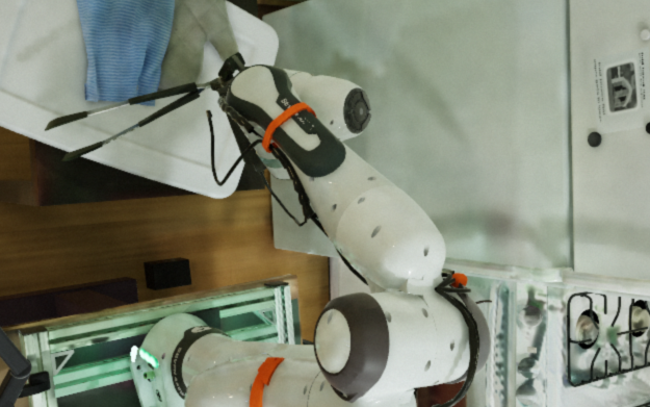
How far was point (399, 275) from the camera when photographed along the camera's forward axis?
2.722 ft

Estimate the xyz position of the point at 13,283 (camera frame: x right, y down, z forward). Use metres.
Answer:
(-0.809, 0.208, 1.956)

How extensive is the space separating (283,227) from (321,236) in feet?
0.691

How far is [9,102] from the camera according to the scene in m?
1.383

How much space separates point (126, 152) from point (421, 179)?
26.52 inches

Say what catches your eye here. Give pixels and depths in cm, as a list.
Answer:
- stove grate (617, 373): 189.3 cm

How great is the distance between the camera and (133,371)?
132.2cm

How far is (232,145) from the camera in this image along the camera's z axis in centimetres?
164.0

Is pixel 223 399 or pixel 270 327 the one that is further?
pixel 270 327

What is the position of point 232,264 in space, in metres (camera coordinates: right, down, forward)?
(-0.286, 0.190, 2.311)

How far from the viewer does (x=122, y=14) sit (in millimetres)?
1485

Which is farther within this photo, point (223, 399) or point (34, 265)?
point (34, 265)

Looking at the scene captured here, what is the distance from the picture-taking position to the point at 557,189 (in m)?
1.427

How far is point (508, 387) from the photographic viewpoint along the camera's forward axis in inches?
74.91

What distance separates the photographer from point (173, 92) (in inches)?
52.16

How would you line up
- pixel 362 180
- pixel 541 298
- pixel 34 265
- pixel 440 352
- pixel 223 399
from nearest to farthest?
pixel 440 352, pixel 362 180, pixel 223 399, pixel 541 298, pixel 34 265

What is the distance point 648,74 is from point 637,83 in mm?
26

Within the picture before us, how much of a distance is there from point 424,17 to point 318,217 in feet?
2.992
